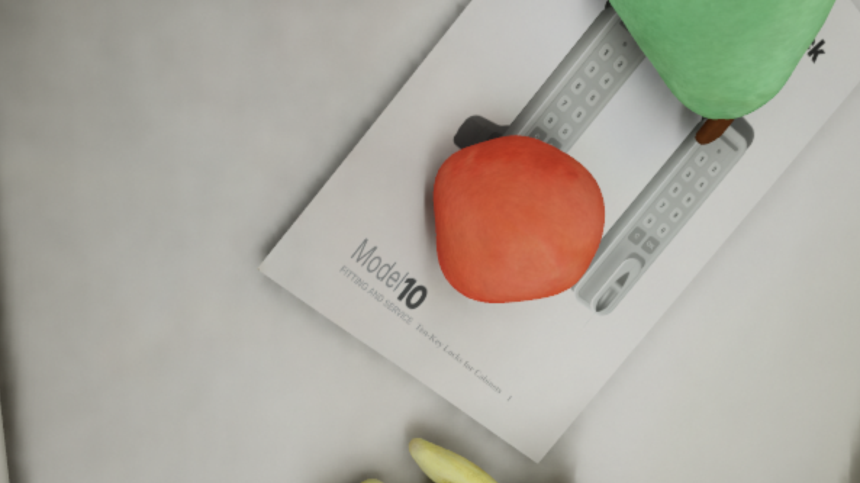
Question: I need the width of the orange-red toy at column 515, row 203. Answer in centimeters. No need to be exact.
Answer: About 5 cm.

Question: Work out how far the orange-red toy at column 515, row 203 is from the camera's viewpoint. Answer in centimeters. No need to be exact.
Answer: Estimated at 26 cm.

